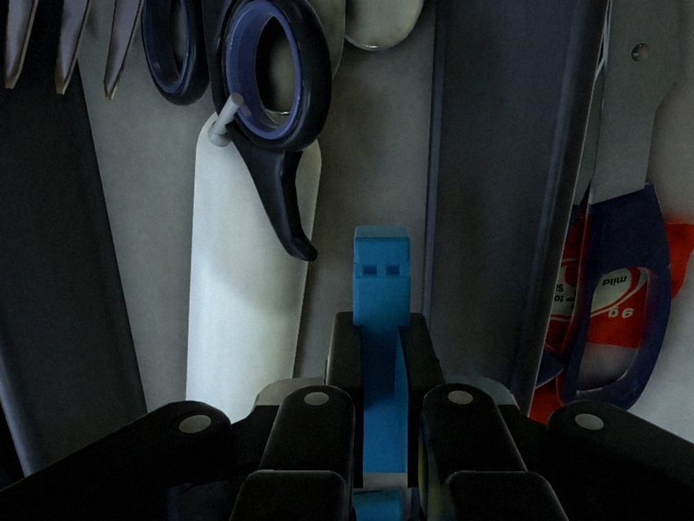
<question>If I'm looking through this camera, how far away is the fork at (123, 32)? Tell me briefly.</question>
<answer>It's about 10.7 cm away.</answer>
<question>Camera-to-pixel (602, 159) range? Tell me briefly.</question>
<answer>I'd estimate 13.3 cm.</answer>
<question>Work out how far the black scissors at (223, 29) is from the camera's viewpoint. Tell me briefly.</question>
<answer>It's roughly 10.0 cm from the lens.</answer>
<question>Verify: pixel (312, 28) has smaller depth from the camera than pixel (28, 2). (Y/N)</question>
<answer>Y.</answer>
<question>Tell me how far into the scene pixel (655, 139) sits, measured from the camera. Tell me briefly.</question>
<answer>Close to 14.2 cm.</answer>
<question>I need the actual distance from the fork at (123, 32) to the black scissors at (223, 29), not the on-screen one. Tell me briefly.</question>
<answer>2.3 cm or so.</answer>
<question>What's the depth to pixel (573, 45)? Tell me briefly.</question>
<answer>8.6 cm.</answer>
